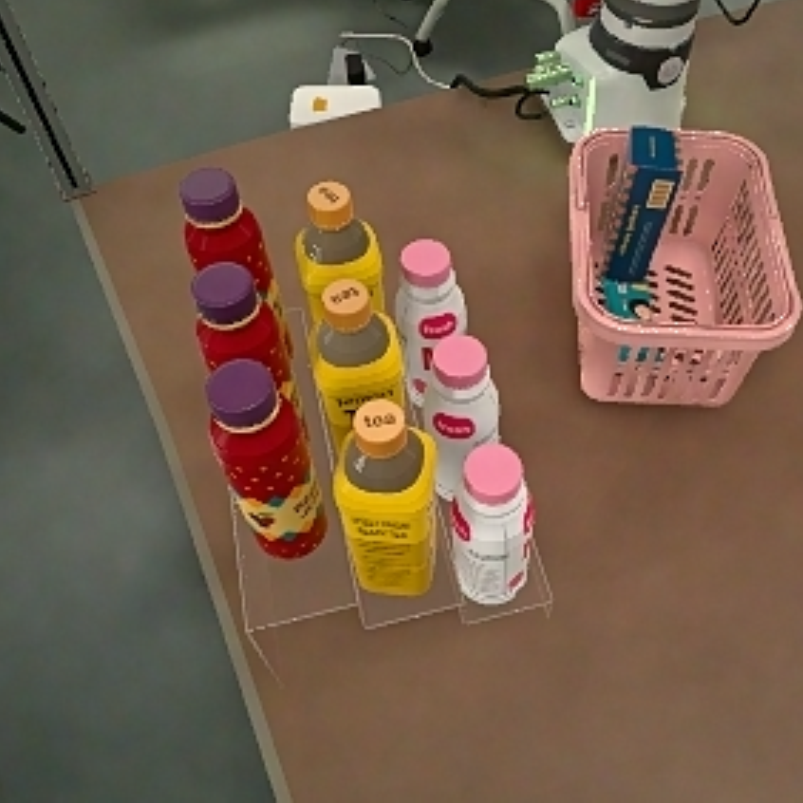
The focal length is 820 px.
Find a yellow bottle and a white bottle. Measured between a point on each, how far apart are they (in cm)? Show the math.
Yellow bottle: pixel (397, 528), depth ≈ 52.8 cm
White bottle: pixel (502, 513), depth ≈ 55.3 cm
Gap in the image plane ≈ 6.9 cm
Depth gap = 55.3 - 52.8 = 2.5 cm
Straight-line distance = sqrt(gap in the image plane^2 + depth gap^2) = sqrt(6.9^2 + 2.5^2) = 7.3 cm
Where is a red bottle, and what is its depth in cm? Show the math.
Pixel: (252, 425)
Edges: (228, 476), (304, 441)
Apparent size = sqrt((304 - 228)^2 + (476 - 441)^2) = 84 px
Physical size ≈ 4.9 cm
Distance from the camera = focal length * physical size / apparent size = 820 * 4.9 / 84 = 47.8 cm
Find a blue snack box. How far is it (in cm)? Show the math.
Pixel: (642, 226)
Edges: (612, 199), (668, 214)
Apparent size = sqrt((668 - 612)^2 + (214 - 199)^2) = 58 px
Physical size ≈ 6.0 cm
Distance from the camera = focal length * physical size / apparent size = 820 * 6.0 / 58 = 84.8 cm
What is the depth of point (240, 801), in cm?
127.8
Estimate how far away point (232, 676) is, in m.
1.384
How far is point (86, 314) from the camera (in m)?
1.809
